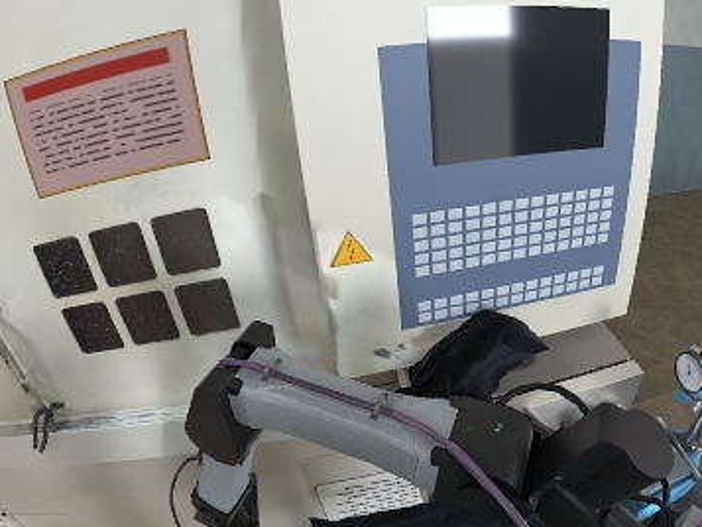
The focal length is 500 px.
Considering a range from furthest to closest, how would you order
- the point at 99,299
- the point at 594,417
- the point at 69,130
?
the point at 99,299 → the point at 69,130 → the point at 594,417

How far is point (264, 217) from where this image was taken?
2.184 feet

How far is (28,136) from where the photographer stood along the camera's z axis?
1.803 feet

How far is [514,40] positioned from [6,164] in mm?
659

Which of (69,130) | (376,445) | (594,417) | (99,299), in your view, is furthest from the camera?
(99,299)

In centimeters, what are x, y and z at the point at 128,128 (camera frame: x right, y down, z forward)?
(-28.5, -16.8, 57.2)

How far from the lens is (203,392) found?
38.3cm

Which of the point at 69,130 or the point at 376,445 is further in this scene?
the point at 69,130

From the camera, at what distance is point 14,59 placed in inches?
19.49

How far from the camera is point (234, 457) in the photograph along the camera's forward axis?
0.431 metres

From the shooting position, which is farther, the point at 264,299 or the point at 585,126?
the point at 264,299

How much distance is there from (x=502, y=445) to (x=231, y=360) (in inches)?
8.96

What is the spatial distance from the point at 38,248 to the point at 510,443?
672mm

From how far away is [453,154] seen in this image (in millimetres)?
517

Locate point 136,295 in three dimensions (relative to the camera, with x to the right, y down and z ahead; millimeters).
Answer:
(-325, 48, 703)

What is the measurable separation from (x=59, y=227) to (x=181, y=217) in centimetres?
18.6

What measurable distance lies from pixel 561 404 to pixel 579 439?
35.5 cm

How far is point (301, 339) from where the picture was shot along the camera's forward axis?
0.785 meters

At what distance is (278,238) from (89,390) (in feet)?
1.503

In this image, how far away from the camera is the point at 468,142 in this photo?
513mm

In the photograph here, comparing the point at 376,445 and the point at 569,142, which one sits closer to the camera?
the point at 376,445

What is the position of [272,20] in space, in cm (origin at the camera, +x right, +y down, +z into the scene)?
(-9.8, -28.4, 53.2)

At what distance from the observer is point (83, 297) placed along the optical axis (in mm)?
687
